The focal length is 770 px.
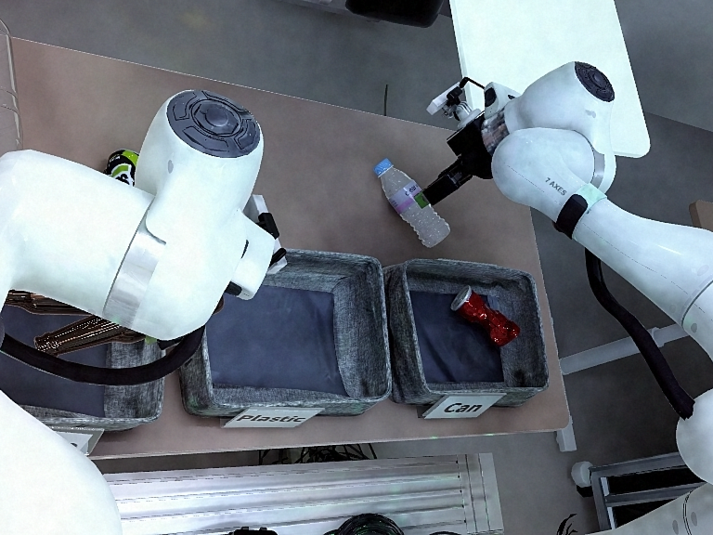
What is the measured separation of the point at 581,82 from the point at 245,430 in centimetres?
64.0

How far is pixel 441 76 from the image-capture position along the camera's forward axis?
2841 millimetres

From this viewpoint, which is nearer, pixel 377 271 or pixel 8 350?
pixel 8 350

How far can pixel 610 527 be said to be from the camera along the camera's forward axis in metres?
2.360

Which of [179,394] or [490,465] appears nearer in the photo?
[179,394]

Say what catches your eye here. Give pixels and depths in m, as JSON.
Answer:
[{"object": "clear plastic bottle", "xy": [399, 191], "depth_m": 1.292}, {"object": "can sign", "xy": [445, 405], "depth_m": 1.189}, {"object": "crumpled red can", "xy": [508, 329], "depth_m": 1.308}]

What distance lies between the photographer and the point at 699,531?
34.03 inches

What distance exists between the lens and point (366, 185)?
1315 mm

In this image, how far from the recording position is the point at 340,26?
2649 millimetres

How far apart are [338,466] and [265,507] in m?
0.146

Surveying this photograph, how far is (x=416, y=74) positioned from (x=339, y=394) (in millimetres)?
1868

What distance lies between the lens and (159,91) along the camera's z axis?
45.66 inches

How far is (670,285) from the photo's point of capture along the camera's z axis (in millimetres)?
862

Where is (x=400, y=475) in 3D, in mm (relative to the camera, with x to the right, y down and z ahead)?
(77, 360, 1330)

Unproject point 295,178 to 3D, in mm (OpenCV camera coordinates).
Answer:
(-98, -143, 1240)

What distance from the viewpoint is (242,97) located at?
123.9 cm

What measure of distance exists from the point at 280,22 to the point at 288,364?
1.687 metres

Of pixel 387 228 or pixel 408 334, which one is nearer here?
pixel 408 334
